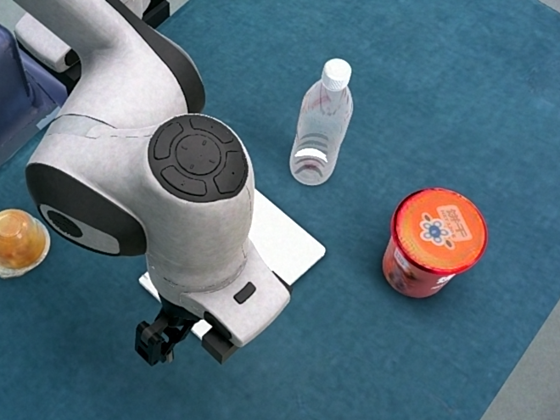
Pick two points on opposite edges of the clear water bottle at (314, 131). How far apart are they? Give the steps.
Real span ~ 6.1 cm
Opposite edges: (297, 127), (342, 139)
Span in the image = sqrt((342 - 297)**2 + (139 - 127)**2) = 47 px
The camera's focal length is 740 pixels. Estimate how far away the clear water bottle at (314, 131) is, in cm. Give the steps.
Distance from the camera = focal length * real span / span in the image = 740 * 6.1 / 47 = 96.0 cm
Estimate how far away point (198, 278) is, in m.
0.597
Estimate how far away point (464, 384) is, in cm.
94.4
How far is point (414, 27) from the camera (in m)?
1.186
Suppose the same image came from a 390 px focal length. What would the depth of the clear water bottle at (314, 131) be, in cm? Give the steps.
Distance from the camera = focal length * real span / span in the image = 390 * 6.1 / 47 = 50.6 cm
